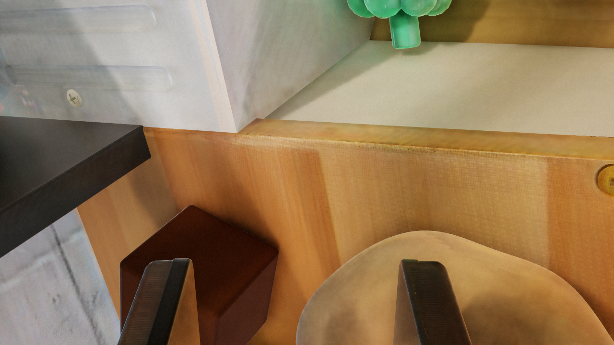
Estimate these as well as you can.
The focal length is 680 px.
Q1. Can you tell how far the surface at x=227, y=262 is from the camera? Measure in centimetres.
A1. It's about 20.1 cm away.

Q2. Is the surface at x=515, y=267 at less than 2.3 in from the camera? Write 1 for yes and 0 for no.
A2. 0

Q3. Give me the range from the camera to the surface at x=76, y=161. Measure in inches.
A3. I'd say 7.9 in.

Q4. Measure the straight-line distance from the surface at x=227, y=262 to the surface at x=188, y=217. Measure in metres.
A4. The distance is about 0.023 m.

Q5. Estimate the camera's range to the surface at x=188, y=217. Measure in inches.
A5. It's about 8.4 in away.

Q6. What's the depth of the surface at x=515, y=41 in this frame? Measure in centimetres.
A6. Roughly 23.3 cm.

